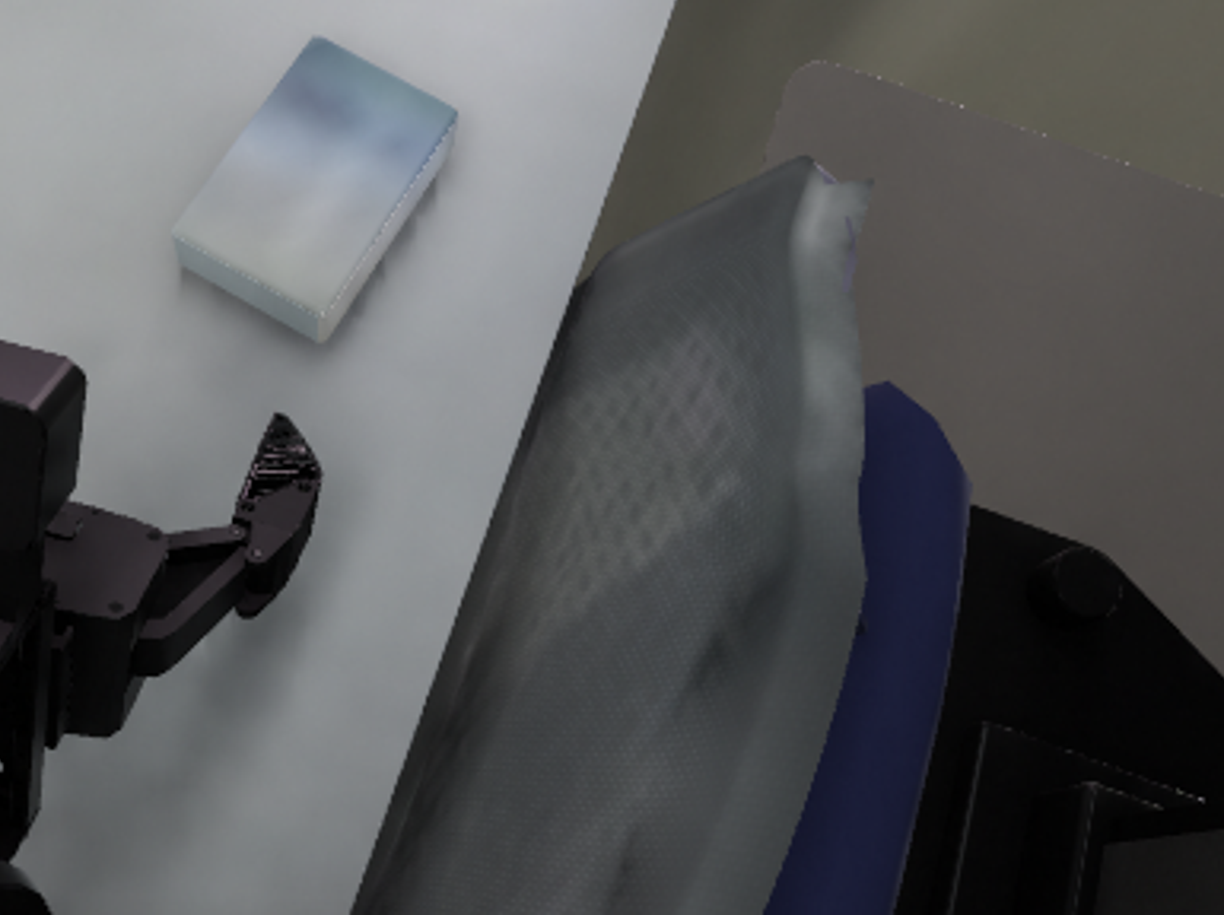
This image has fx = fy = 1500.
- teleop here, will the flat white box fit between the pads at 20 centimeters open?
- yep
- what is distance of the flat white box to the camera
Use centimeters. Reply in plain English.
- Looking through the camera, the flat white box is about 66.2 centimeters away.
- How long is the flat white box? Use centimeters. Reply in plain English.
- The estimate for the length of the flat white box is 12.6 centimeters.
